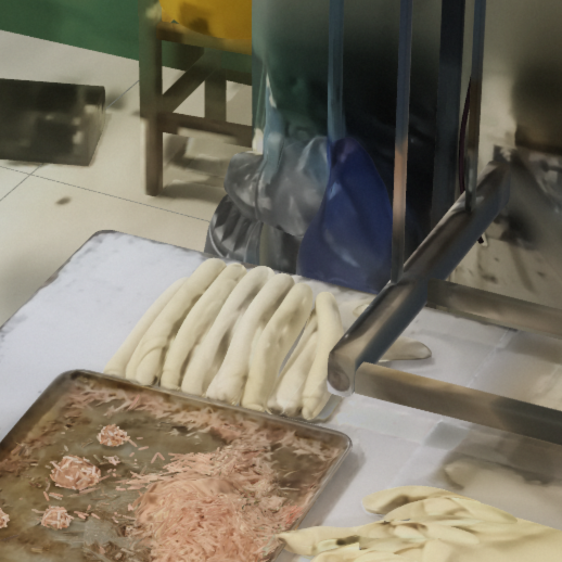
Prompt: the depth at the dough stick at [238, 366], in meters? No need to be exact. Reply in plain English.
Response: Roughly 4.4 m from the viewpoint.

Prompt: Tell me the distance between the dough stick at [238, 366] and the spot at [272, 279]. I need it in meters. No need to be exact. Reply in plain English.
Response: Around 0.2 m.

Prompt: Based on this photo, what's the distance between the spot at [59, 408] and the spot at [460, 497], in meters? No need to be exact. Reply in plain English.
Response: approx 0.6 m

Prompt: Estimate the distance between the camera and the spot at [164, 502]. I need it in meters. No need to be exact. Reply in plain English.
Response: Somewhere near 4.2 m.

Prompt: Can you tell how far the spot at [293, 392] is from the camera, in meters? No need to be exact. Reply in plain English.
Response: It's about 4.4 m away.

Prompt: From the camera, how far is the spot at [272, 279], in meters? No need to be exact. Reply in plain English.
Response: Its depth is about 4.6 m.

Prompt: What's the distance to the spot at [59, 408] from the camera position, in meters? No need to be exact. Reply in plain English.
Response: 4.4 m or so.

Prompt: does the spot at [257, 550] sit further than 7.6 m away from the lens
Reply YES or NO.
Response: NO

